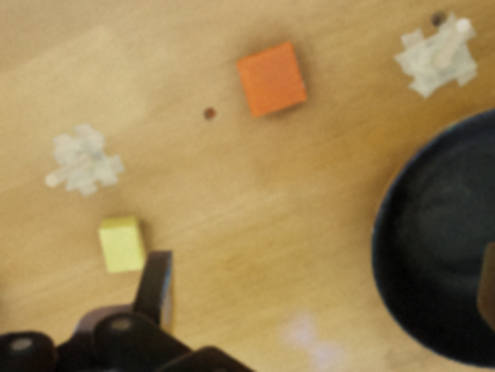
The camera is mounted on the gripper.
Q1. How wide is the orange block @ (263,88) from the gripper's point of view?
a. 2 cm b. 4 cm c. 6 cm d. 1 cm
A1. b.

Q2. Need depth of the yellow block @ (116,231) from the camera.
a. 130 cm b. 72 cm c. 23 cm d. 41 cm
A2. d.

Q3. is the yellow block @ (116,231) thinner than 1 cm across
a. Yes b. No
A3. b.

Q4. Distance of the orange block @ (263,88) from the lens?
a. 20 cm b. 36 cm
A4. b.

